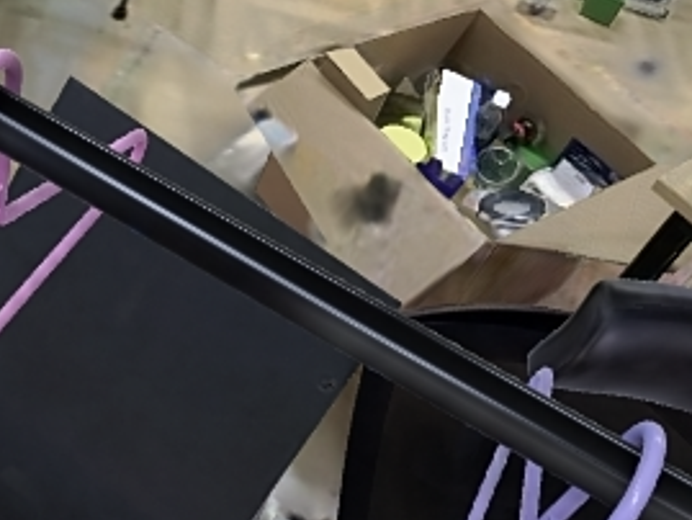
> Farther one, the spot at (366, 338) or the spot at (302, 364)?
The spot at (302, 364), it's more distant.
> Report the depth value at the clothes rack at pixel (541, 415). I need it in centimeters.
The clothes rack at pixel (541, 415) sits about 37.7 centimetres away.
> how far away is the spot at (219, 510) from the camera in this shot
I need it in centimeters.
The spot at (219, 510) sits about 120.4 centimetres away.
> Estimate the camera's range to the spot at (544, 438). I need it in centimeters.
Looks like 37.6 centimetres.
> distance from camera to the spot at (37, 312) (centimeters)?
About 122.6 centimetres.
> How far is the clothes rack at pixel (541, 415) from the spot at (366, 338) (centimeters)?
Straight line: 6.2 centimetres.
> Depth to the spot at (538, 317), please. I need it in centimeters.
Looks like 115.7 centimetres.
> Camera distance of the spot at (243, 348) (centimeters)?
That's 118.0 centimetres.
